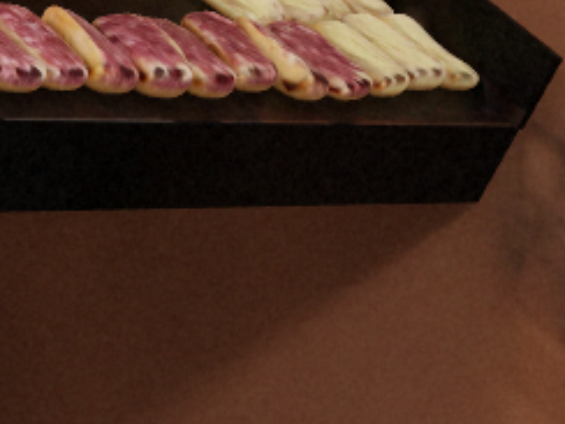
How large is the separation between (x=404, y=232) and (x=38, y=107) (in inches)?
31.85

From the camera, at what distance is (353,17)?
3454mm

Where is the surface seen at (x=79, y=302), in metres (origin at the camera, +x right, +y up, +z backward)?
(-0.260, -0.116, -3.935)

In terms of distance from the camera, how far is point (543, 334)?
3497mm

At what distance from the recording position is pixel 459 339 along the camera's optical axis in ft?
11.707

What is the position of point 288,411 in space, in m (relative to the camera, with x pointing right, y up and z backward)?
(0.007, -0.242, -3.728)

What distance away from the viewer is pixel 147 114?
9.907ft

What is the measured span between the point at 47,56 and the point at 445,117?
62.6 centimetres

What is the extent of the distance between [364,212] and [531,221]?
238mm

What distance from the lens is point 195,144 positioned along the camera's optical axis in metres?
3.085

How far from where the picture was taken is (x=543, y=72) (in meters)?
3.472

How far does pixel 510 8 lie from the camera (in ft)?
11.528

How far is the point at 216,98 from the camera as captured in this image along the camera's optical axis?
314.4 centimetres

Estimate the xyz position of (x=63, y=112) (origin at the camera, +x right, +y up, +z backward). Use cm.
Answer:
(-21.0, 9.5, -292.8)

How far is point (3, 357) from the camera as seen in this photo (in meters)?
4.021
